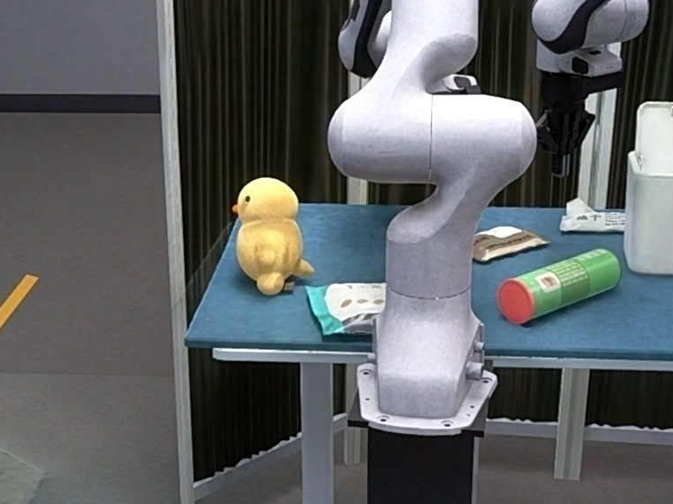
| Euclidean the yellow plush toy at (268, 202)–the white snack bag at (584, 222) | 0.61 meters. |
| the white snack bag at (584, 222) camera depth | 2.22 meters. |
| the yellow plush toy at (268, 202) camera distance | 1.95 meters. |
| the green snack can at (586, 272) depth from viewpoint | 1.90 meters. |
